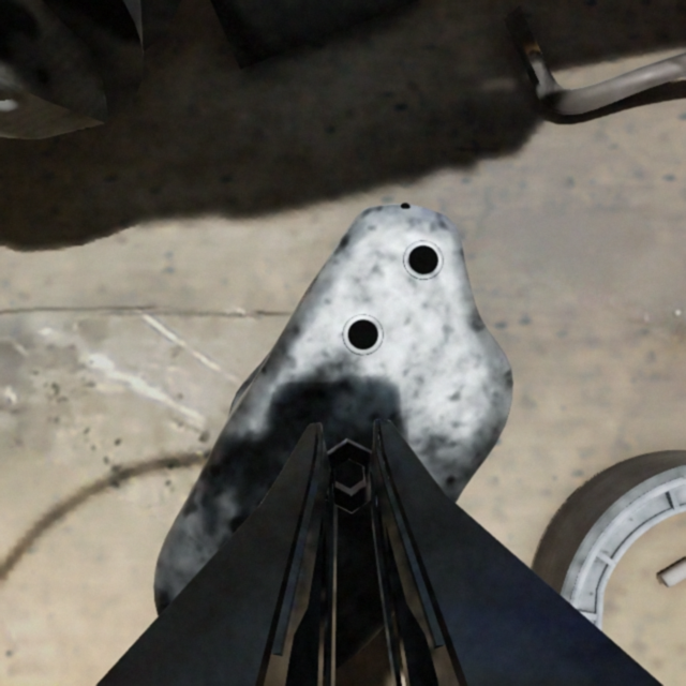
Taking 6.1 centimetres as the threshold, is the point at 476,378 beyond it from the camera? yes
From this vantage point, how far off is the point at 677,504 in centimetres? 15.9
I'm wondering how far the point at 288,494 is from the point at 315,453. Measure in centimetres. 1.6
i need the depth for the point at 288,494
Measure in centimetres. 6.7
I'm wondering how far the point at 114,85 is from the point at 677,504. Measure in centimetres. 27.2
